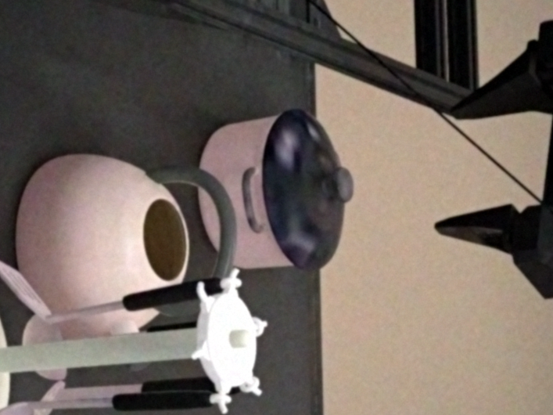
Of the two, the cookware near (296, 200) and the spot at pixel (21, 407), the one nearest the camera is the spot at pixel (21, 407).
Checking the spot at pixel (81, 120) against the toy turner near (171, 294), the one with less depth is the toy turner near (171, 294).
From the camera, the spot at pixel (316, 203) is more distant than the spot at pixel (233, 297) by 1.2 ft.
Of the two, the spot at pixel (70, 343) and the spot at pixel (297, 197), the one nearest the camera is the spot at pixel (70, 343).
